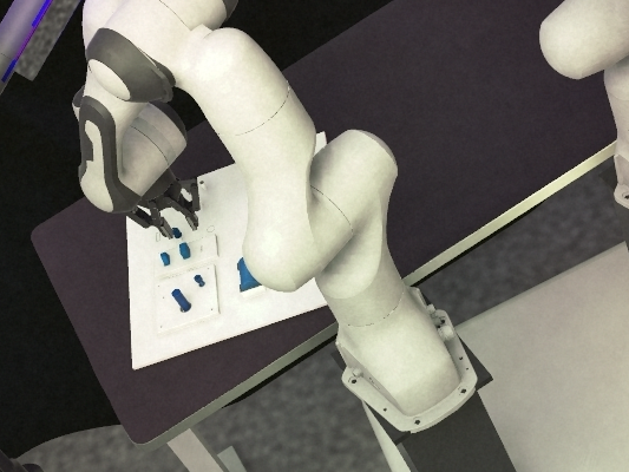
What's the distance from my viewpoint to the point at x=234, y=279 in feet? Just the number.
Answer:
7.7
What's the camera's distance to the light stand at x=8, y=47 in feet? Just the number.
Answer:
5.9
please estimate depth for the point at x=208, y=32
Answer in feet. Just the number.
Answer:
5.7
